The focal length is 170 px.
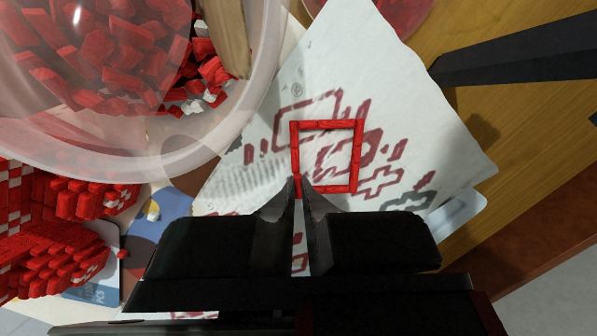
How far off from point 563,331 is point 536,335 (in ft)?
0.383

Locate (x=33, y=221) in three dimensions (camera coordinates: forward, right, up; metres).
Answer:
(0.136, -0.208, -0.042)

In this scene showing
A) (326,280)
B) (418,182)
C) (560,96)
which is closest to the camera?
(326,280)

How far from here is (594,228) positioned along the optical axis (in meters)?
0.463

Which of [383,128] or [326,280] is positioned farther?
[383,128]

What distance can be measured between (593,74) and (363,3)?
313mm

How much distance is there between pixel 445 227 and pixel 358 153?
0.631 m

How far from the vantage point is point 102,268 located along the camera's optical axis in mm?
208

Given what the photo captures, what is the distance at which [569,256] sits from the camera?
0.485 metres

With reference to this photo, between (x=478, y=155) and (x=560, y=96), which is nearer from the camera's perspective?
(x=478, y=155)

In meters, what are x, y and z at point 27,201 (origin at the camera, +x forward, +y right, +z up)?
(0.125, -0.195, -0.024)

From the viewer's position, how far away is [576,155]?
1.679 ft

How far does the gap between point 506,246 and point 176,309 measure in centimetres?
93.8

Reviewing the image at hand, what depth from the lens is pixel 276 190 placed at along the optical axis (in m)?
0.174

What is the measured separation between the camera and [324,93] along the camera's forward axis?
138 millimetres

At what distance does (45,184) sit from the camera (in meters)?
0.122

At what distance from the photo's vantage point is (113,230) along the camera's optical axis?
191mm
